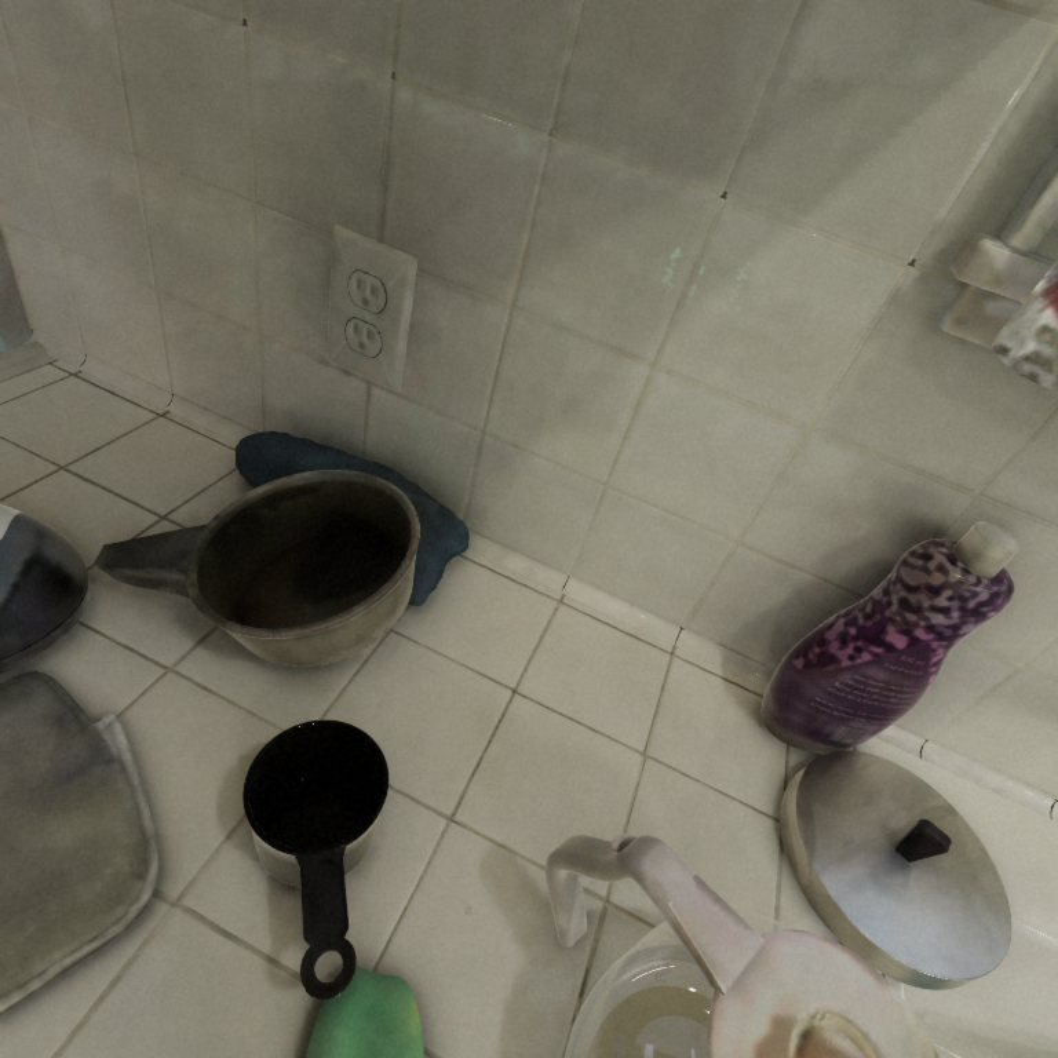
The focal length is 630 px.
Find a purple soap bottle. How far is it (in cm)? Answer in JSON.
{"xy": [878, 639], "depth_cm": 43.5}
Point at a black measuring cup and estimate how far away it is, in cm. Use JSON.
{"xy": [343, 791], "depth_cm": 40.8}
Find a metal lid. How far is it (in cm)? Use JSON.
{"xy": [849, 816], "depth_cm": 45.9}
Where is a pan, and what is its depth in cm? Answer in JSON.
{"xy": [283, 580], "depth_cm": 51.1}
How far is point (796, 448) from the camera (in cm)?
44.4
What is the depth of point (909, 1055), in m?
0.244
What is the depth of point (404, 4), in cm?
37.9
